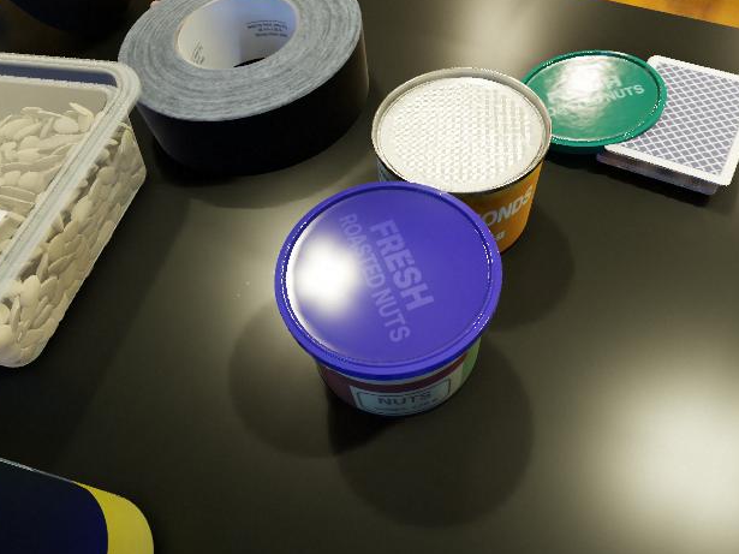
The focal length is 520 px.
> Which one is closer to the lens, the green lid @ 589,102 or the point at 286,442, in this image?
The point at 286,442
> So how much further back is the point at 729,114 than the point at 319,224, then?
76 mm
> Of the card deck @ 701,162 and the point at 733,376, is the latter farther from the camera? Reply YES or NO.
NO
